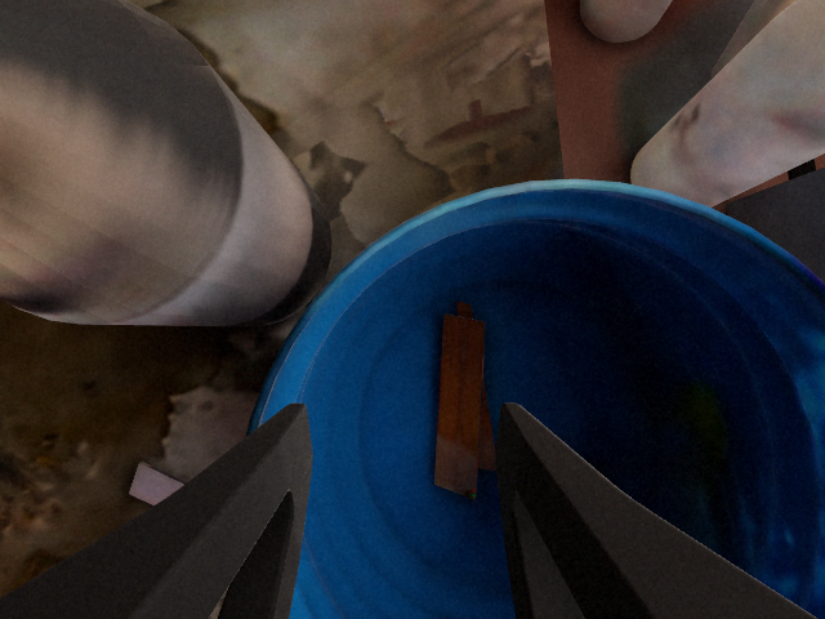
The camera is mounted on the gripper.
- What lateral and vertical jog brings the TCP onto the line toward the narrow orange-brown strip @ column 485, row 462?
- 4.0 centimeters to the right, 13.1 centimeters down
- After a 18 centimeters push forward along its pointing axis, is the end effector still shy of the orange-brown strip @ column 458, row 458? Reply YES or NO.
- NO
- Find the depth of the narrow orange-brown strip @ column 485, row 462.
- 25.6 centimeters
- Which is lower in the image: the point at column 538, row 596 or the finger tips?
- the point at column 538, row 596
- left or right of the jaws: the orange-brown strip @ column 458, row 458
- right
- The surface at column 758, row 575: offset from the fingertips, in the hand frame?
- 13.4 centimeters to the right, 11.7 centimeters down, 4.7 centimeters forward
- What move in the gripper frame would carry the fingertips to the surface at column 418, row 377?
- 0.5 centimeters to the right, 9.8 centimeters down, 14.8 centimeters forward
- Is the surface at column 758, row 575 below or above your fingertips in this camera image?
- below
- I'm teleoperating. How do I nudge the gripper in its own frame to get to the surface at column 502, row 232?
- 4.3 centimeters to the right, 1.6 centimeters down, 14.9 centimeters forward
